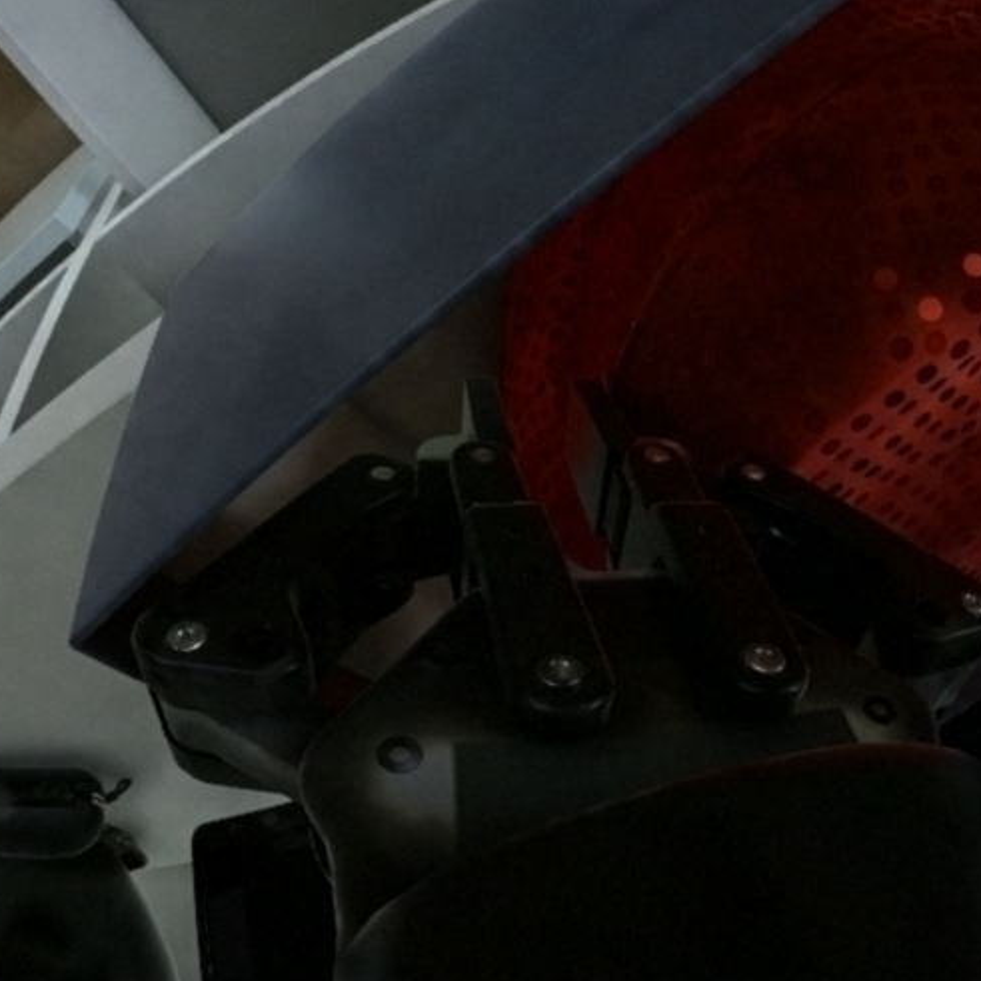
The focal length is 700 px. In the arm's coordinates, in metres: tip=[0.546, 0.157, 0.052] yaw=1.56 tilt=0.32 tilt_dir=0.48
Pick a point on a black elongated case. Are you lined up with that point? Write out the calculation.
Black elongated case: at (34, 816)
Spot straight below the gripper: (511, 356)
Offset right in the picture ~ -0.270 m
Offset up in the picture ~ -0.297 m
Picture right, in the arm's axes = (cos(yaw), sin(yaw)) = (cos(1.56), sin(1.56)) = (0.011, 1.000)
Picture up, in the arm's axes = (-sin(yaw), cos(yaw)) = (-1.000, 0.011)
Move = offset right * picture right + offset up * picture up = -0.270 * (0.011, 1.000) + (-0.297) * (-1.000, 0.011) = (0.294, -0.273) m
Goal = tip + move = (0.546, 0.157) + (0.294, -0.273) = (0.840, -0.116) m
Length of the move = sqrt(0.294**2 + (-0.273)**2) = 0.401 m
Lined up (within 0.02 m)? 0.401 >= 0.02, so no
